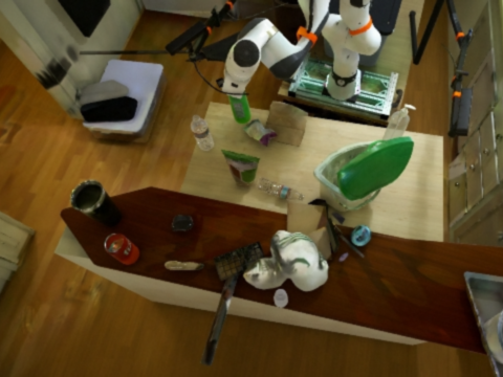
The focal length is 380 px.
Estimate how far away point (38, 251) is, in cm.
228.7
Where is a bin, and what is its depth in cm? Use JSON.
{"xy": [389, 158], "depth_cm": 118.8}
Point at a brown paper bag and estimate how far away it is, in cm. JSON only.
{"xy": [286, 126], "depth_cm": 167.0}
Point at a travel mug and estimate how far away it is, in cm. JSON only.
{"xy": [102, 203], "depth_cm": 116.6}
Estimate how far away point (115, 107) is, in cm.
252.9
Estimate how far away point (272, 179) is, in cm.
155.7
